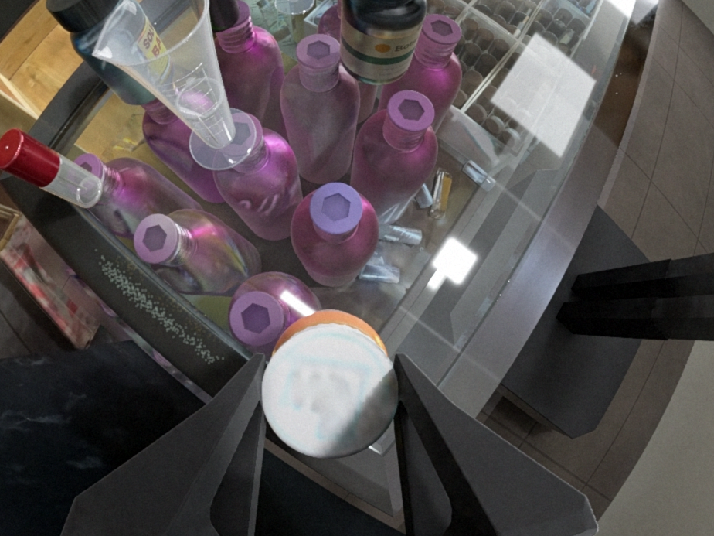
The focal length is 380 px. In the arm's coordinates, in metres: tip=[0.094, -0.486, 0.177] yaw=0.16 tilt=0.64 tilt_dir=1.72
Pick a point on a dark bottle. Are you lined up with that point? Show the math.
Dark bottle: at (387, 39)
Going straight down, the gripper lands at: (328, 340)
Error right in the picture: about 0.035 m
Error up in the picture: about 0.175 m
Picture right, in the arm's axes = (cos(yaw), sin(yaw)) = (cos(0.16), sin(0.16)) = (0.987, 0.159)
Picture up, in the arm's axes = (-sin(yaw), cos(yaw)) = (-0.159, 0.987)
Move = error right * picture right + error up * picture up = 0.035 * (0.987, 0.159) + 0.175 * (-0.159, 0.987) = (0.007, 0.178) m
Goal = tip + move = (0.094, -0.486) + (0.007, 0.178) = (0.101, -0.308) m
Length of the move = sqrt(0.007^2 + 0.178^2) = 0.178 m
Lined up (within 0.02 m)? 0.178 >= 0.02, so no
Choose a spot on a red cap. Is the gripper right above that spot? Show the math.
Red cap: at (25, 150)
Going straight down, the gripper lands at: (328, 340)
Error right in the picture: about -0.163 m
Error up in the picture: about 0.100 m
Picture right, in the arm's axes = (cos(yaw), sin(yaw)) = (cos(0.16), sin(0.16)) = (0.987, 0.159)
Picture up, in the arm's axes = (-sin(yaw), cos(yaw)) = (-0.159, 0.987)
Move = error right * picture right + error up * picture up = -0.163 * (0.987, 0.159) + 0.100 * (-0.159, 0.987) = (-0.177, 0.073) m
Goal = tip + move = (0.094, -0.486) + (-0.177, 0.073) = (-0.083, -0.413) m
Length of the move = sqrt((-0.177)^2 + 0.073^2) = 0.191 m
Lined up (within 0.02 m)? 0.191 >= 0.02, so no
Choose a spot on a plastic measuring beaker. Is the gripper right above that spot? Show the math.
Plastic measuring beaker: at (176, 20)
Going straight down, the gripper lands at: (328, 340)
Error right in the picture: about -0.072 m
Error up in the picture: about 0.154 m
Picture right, in the arm's axes = (cos(yaw), sin(yaw)) = (cos(0.16), sin(0.16)) = (0.987, 0.159)
Picture up, in the arm's axes = (-sin(yaw), cos(yaw)) = (-0.159, 0.987)
Move = error right * picture right + error up * picture up = -0.072 * (0.987, 0.159) + 0.154 * (-0.159, 0.987) = (-0.096, 0.141) m
Goal = tip + move = (0.094, -0.486) + (-0.096, 0.141) = (-0.002, -0.345) m
Length of the move = sqrt((-0.096)^2 + 0.141^2) = 0.171 m
Lined up (within 0.02 m)? 0.171 >= 0.02, so no
